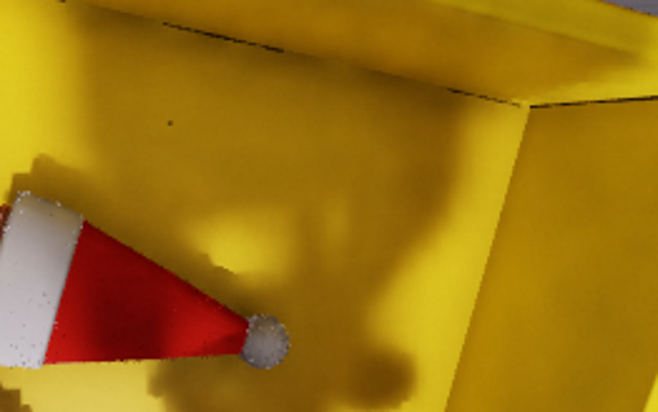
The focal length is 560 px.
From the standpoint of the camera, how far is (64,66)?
0.116 meters

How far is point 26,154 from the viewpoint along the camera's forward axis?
115mm

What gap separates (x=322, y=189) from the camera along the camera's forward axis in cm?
13.7

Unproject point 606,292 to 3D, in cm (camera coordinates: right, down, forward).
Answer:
(5.2, 1.8, 11.7)

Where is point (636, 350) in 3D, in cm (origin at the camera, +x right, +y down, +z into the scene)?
(5.4, 2.7, 10.8)

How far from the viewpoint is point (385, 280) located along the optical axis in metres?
0.145

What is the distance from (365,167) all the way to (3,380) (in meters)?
0.101

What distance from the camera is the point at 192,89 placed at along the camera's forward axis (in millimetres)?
125

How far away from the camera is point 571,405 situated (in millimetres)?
118

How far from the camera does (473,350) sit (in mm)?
151

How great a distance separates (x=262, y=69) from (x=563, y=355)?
0.294ft

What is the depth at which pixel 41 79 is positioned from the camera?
0.375ft

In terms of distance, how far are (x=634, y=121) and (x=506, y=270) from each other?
1.69 inches
